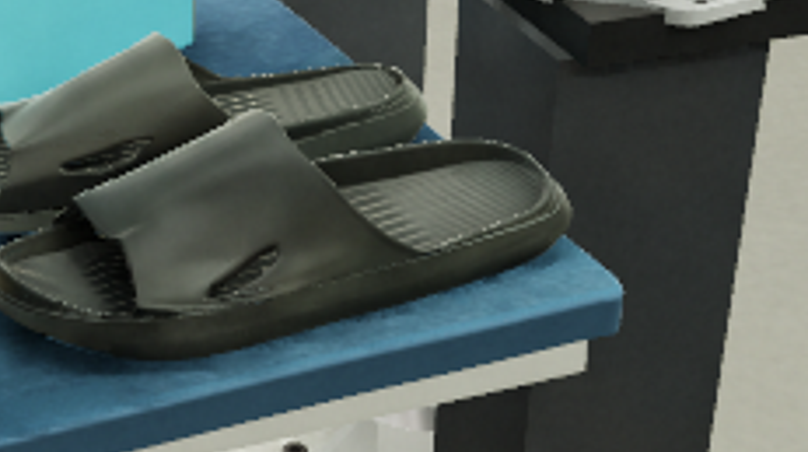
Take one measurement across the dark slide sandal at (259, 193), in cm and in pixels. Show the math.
Actual span ~ 10.5 cm
Edge pixels: (238, 116), (299, 332)
Span in pixels = sqrt((299 - 238)**2 + (332 - 116)**2) = 224 px
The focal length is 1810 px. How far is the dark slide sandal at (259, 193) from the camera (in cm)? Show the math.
Depth = focal length * actual span / span in pixels = 1810 * 10.5 / 224 = 84.8 cm
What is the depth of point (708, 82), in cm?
108.4
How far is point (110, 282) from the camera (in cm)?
80.7
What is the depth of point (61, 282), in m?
0.806
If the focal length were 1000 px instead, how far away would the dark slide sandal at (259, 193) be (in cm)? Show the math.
Depth = focal length * actual span / span in pixels = 1000 * 10.5 / 224 = 46.9 cm
